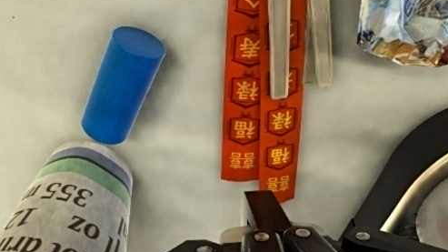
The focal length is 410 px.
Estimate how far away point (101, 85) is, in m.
0.21
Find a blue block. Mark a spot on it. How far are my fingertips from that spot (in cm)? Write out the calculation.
Where the fingertips would meet: at (253, 214), depth ~ 16.6 cm
Blue block: at (105, 118), depth ~ 21.6 cm
Forward = object depth - fingertip depth = 21.6 - 16.6 = 5.0 cm
Right of the fingertips ~ -7.3 cm
Down from the fingertips ~ -3.9 cm
Total distance = sqrt(forward**2 + right**2 + down**2) = sqrt(5.0**2 + (-7.3)**2 + (-3.9)**2) = 9.7 cm
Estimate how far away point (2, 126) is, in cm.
26.2
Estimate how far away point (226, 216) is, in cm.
29.6
